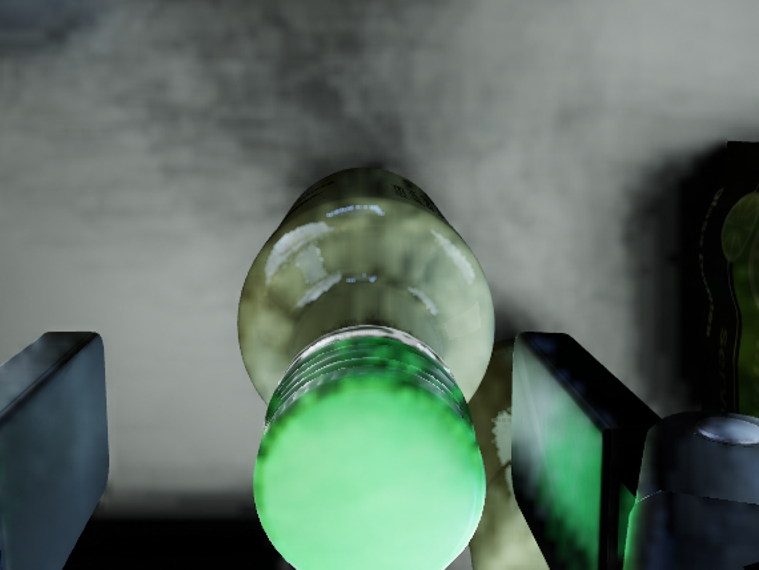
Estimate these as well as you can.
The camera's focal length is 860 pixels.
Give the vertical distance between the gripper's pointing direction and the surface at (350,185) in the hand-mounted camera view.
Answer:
2.1 cm up
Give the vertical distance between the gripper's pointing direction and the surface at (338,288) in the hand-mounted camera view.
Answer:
0.9 cm up
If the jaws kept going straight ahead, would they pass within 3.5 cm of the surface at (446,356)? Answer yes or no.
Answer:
yes
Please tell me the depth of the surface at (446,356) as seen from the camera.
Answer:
~14.4 cm
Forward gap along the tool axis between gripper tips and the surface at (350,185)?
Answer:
~7.5 cm
